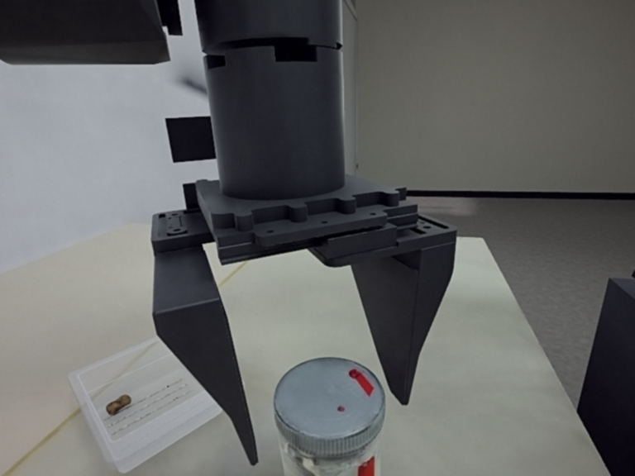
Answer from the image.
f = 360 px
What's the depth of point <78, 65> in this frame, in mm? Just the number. 772
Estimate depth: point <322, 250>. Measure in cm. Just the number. 13.4
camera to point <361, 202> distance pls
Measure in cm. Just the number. 14.4
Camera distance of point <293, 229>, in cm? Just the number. 12.2
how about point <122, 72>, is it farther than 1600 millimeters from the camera No
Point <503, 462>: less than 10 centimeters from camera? No
